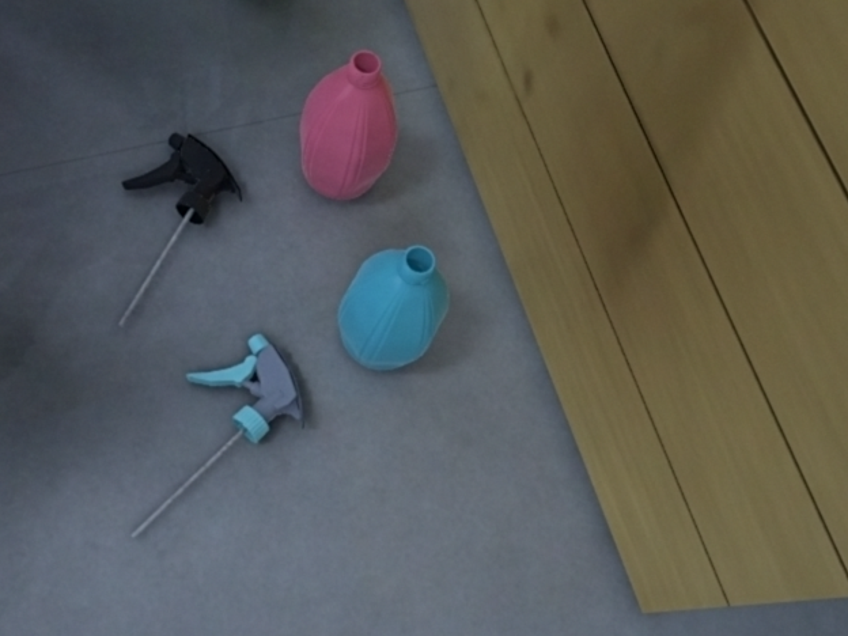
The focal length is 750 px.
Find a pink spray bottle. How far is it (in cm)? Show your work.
Pixel: (364, 136)
Edge pixels: (300, 125), (396, 125)
Size in the image = 396 − 300 = 96 px
Actual size ≈ 8.6 cm
Distance from the camera = focal length × actual size / size in the image = 750 × 8.6 / 96 = 67.2 cm
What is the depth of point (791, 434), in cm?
44.8
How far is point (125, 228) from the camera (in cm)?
67.4
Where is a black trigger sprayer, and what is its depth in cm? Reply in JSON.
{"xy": [214, 170], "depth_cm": 67.7}
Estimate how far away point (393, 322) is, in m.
0.571
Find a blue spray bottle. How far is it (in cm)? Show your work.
Pixel: (393, 328)
Edge pixels: (352, 284), (437, 328)
Size in the image = √((437 − 352)² + (328 − 284)²) = 96 px
Actual size ≈ 7.6 cm
Distance from the camera = focal length × actual size / size in the image = 750 × 7.6 / 96 = 59.4 cm
